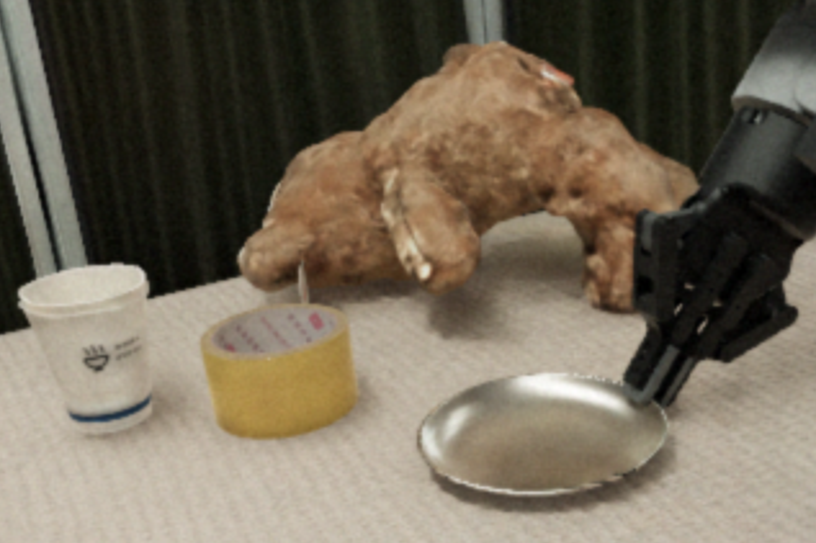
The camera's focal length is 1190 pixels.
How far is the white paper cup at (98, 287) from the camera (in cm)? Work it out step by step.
Physical span ~ 7.3 cm
Opposite edges: (23, 299), (143, 281)
Apparent span = sqrt((143 - 23)**2 + (299 - 281)**2) = 121 px
Depth = focal length * physical span / apparent span = 1190 * 7.3 / 121 = 71.8 cm
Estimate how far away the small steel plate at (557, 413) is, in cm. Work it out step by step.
Physical span ~ 13.8 cm
Opposite edges: (417, 434), (666, 434)
Apparent span = 666 - 417 = 249 px
Depth = focal length * physical span / apparent span = 1190 * 13.8 / 249 = 66.0 cm
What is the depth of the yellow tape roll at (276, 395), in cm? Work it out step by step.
Physical span ~ 8.9 cm
Opposite edges: (208, 382), (354, 360)
Apparent span = sqrt((354 - 208)**2 + (382 - 360)**2) = 148 px
Depth = focal length * physical span / apparent span = 1190 * 8.9 / 148 = 71.6 cm
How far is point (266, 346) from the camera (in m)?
0.774
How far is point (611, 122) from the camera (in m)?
0.829
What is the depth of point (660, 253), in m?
0.641
